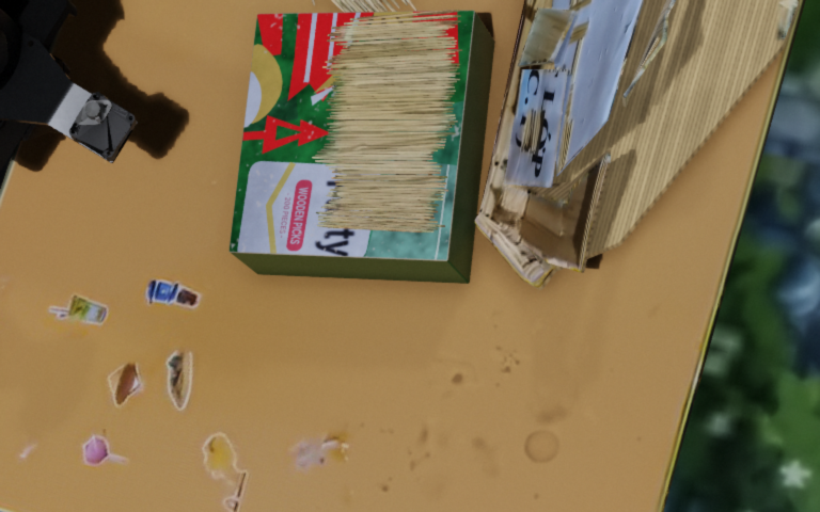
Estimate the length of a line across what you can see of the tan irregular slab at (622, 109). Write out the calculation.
Real size: about 12.1 cm
Endpoints: (518, 23), (688, 164)
Size in pixels = sqrt((688 - 518)^2 + (164 - 23)^2) = 221 px
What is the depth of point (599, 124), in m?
0.97
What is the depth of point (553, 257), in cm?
105.5
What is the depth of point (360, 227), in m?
1.07
